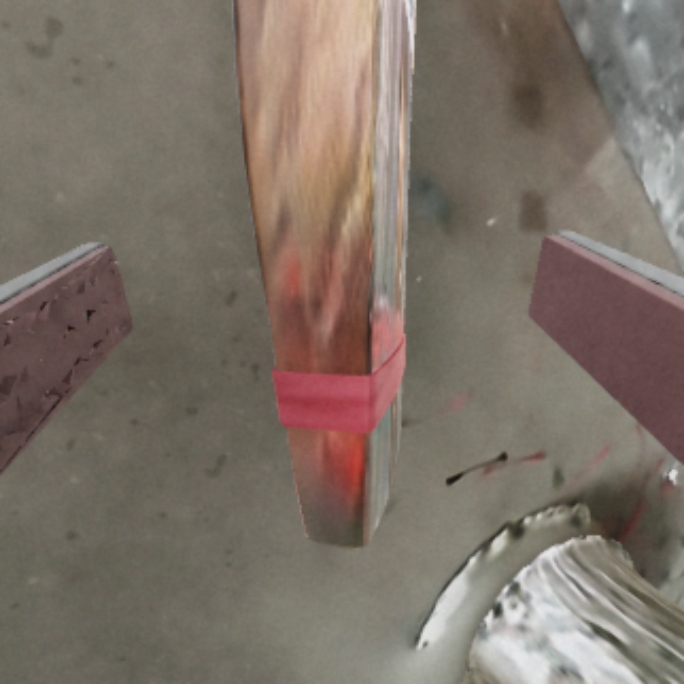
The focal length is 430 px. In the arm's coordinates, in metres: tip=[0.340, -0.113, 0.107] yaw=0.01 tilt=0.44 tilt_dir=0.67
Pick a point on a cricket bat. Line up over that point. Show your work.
Cricket bat: at (302, 9)
Going straight down, the gripper lands at: (299, 276)
Error right in the image ≈ 0.005 m
Error up in the image ≈ 0.068 m
Image right, in the arm's axes = (cos(yaw), sin(yaw)) = (cos(0.01), sin(0.01)) = (1.000, 0.010)
Image up, in the arm's axes = (-sin(yaw), cos(yaw)) = (-0.010, 1.000)
Move = error right · image right + error up · image up = 0.005 · (1.000, 0.010) + 0.068 · (-0.010, 1.000) = (0.004, 0.068) m
New position = tip + move = (0.340, -0.113) + (0.004, 0.068) = (0.344, -0.045) m
Length of the move = √(0.004² + 0.068²) = 0.068 m
Lined up to begin with (within 0.02 m)? 0.068 ≥ 0.02, so no
